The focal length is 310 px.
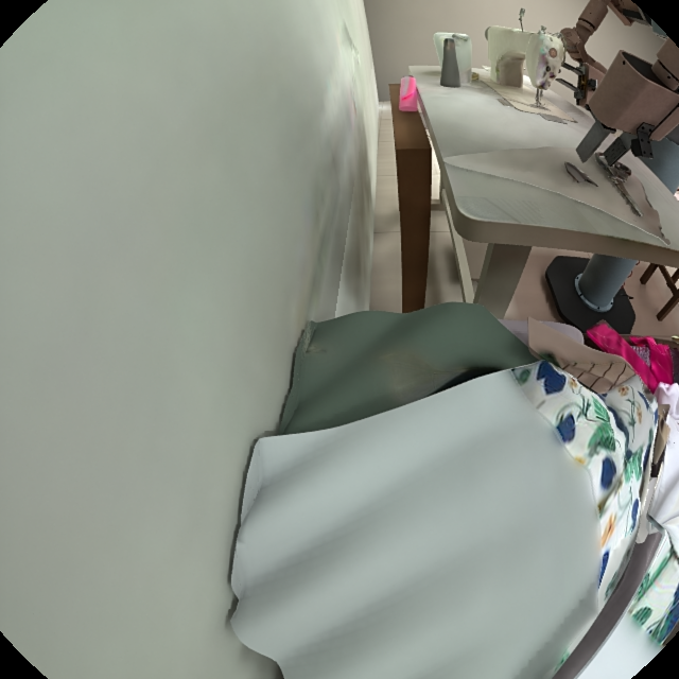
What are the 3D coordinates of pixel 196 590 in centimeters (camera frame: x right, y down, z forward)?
(-10.0, 17.5, 14.9)

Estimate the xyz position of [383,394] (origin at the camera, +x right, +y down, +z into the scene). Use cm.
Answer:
(5.1, 6.3, 35.1)

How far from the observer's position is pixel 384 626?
0.534 ft

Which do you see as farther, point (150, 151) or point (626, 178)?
point (626, 178)

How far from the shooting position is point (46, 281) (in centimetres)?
7.9

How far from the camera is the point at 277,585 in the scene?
0.619 feet

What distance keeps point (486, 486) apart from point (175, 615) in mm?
255

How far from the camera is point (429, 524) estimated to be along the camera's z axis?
20.9cm

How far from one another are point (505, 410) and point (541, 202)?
0.285 m

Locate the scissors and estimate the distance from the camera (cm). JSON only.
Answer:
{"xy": [614, 173], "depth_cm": 33.4}

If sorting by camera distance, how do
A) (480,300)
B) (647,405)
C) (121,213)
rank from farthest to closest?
(480,300) → (647,405) → (121,213)

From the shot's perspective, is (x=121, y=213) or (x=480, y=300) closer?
(x=121, y=213)

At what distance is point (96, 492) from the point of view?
9.6 cm

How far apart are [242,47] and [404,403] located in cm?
41.2

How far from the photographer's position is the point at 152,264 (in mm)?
141

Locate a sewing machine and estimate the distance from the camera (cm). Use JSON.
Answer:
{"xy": [511, 47], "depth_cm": 50.3}

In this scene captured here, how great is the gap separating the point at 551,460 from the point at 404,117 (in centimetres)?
87.2

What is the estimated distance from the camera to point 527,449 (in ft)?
0.772

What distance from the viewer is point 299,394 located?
362 millimetres

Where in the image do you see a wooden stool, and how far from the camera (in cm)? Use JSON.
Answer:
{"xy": [651, 270], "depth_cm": 94.0}

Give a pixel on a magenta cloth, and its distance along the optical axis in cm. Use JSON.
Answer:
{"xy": [663, 357], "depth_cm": 47.4}
